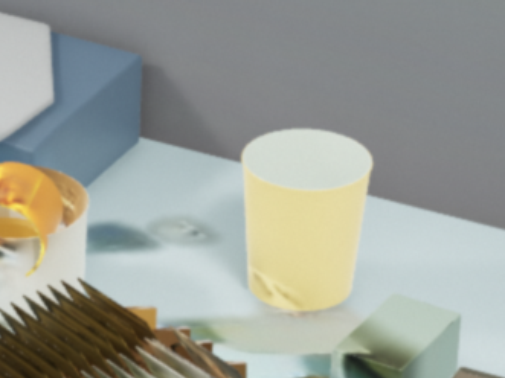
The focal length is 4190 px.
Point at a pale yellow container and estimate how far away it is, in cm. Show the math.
Position in the image: (293, 218)
Opposite edges: (306, 129), (306, 310)
Size in the image = 310 − 129 = 181 px
Real size ≈ 16.6 cm
Distance = focal length × real size / size in the image = 4190 × 16.6 / 181 = 384.3 cm
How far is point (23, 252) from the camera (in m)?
3.70
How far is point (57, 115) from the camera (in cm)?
388.9
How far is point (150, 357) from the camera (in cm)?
348.1
